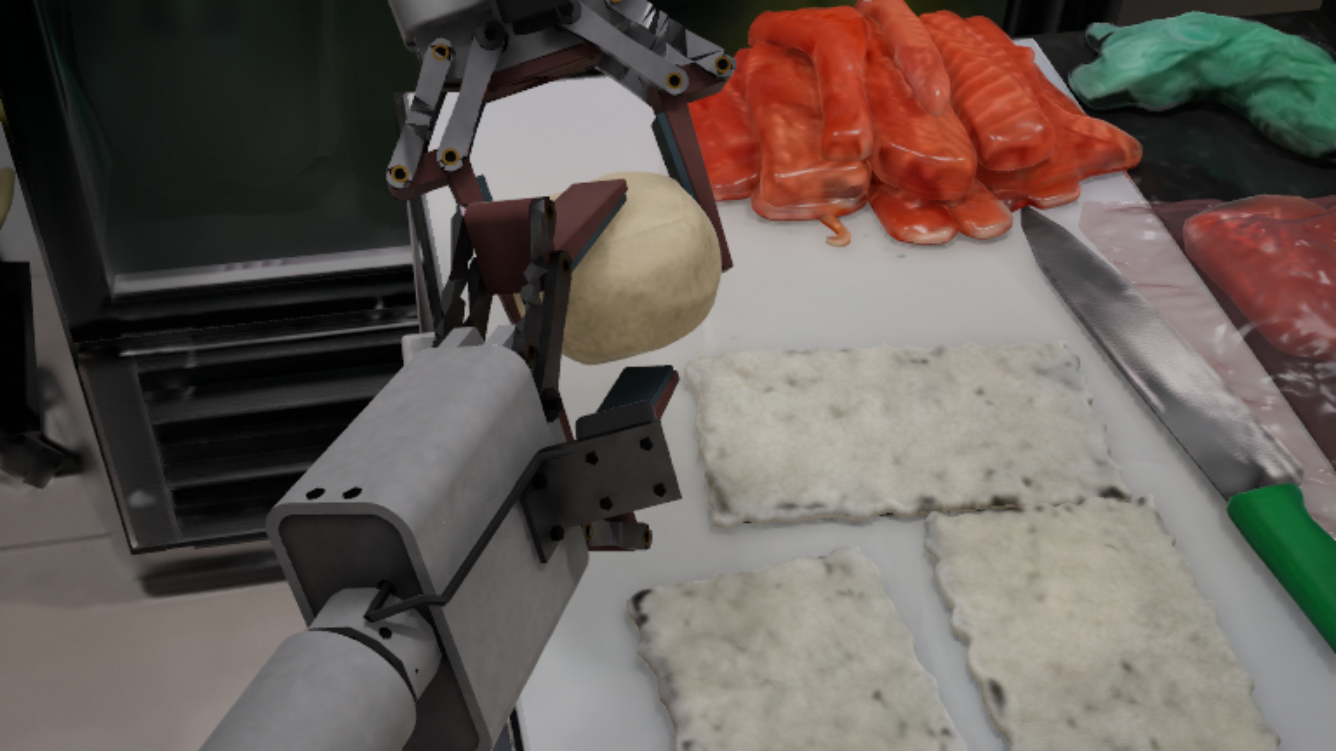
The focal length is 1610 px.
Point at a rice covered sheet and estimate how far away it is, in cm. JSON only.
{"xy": [861, 449], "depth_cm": 74.8}
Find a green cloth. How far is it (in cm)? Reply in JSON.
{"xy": [1230, 66], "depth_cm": 96.3}
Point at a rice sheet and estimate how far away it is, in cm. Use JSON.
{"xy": [1079, 611], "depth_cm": 68.6}
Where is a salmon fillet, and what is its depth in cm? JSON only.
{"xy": [905, 131], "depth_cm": 87.5}
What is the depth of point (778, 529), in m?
0.723
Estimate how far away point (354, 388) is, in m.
1.729
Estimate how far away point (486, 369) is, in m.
0.450
